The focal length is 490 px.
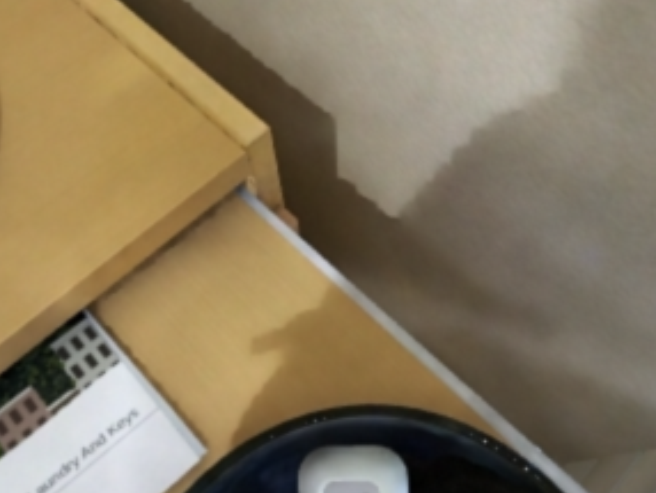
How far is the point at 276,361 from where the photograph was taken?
25.4 cm

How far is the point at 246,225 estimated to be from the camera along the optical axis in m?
0.295

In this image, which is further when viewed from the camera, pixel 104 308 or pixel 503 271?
pixel 503 271

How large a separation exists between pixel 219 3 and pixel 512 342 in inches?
15.77

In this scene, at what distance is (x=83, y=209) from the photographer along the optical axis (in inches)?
10.19

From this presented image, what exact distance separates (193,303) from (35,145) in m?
0.122

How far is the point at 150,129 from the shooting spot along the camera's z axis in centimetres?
28.4

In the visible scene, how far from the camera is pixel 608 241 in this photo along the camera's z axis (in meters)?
0.288

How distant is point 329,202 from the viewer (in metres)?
0.555

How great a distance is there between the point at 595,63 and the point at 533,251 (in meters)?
0.141

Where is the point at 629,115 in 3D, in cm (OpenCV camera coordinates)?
(13.9, -5.6, 23.7)

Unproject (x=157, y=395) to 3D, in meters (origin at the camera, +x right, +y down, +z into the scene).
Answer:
(-0.089, 0.080, 0.242)

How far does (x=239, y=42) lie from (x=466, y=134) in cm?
25.3

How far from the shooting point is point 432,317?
54.2cm

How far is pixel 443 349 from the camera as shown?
1.888 feet

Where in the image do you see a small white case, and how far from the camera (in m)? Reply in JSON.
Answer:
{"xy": [349, 478], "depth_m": 0.176}
